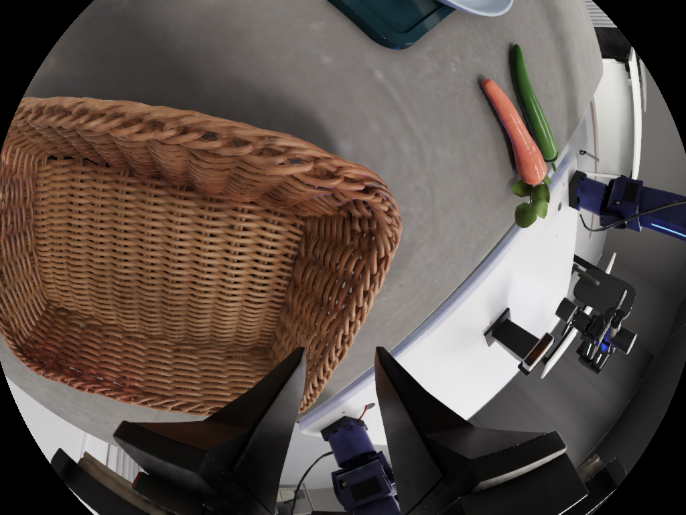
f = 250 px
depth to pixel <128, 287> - 13.0 centimeters
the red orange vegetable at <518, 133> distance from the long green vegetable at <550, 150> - 9.1 centimeters
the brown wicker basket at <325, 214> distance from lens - 15.1 centimeters
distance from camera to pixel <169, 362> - 15.0 centimeters
